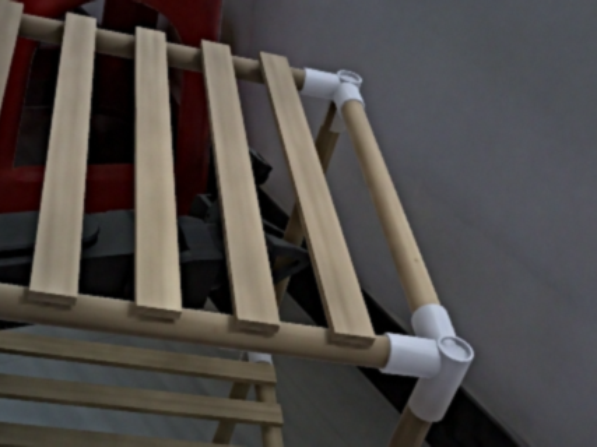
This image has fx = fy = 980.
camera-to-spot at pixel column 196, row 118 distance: 1368 mm
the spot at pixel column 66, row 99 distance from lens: 625 mm
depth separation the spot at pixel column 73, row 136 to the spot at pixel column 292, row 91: 145 mm
